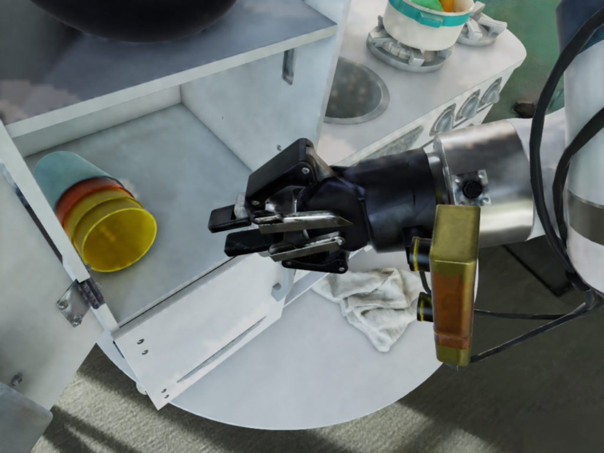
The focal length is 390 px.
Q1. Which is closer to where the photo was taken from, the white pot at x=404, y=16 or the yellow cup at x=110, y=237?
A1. The yellow cup.

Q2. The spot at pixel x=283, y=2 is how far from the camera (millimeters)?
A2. 317 mm.

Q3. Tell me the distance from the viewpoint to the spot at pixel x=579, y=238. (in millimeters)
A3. 196 mm.

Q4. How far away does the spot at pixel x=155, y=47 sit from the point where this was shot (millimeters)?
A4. 250 mm.

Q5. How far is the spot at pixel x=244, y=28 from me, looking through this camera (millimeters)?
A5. 282 mm.

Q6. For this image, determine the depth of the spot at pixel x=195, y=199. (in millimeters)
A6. 489 mm.

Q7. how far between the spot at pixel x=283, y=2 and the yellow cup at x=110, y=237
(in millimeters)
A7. 301 mm.

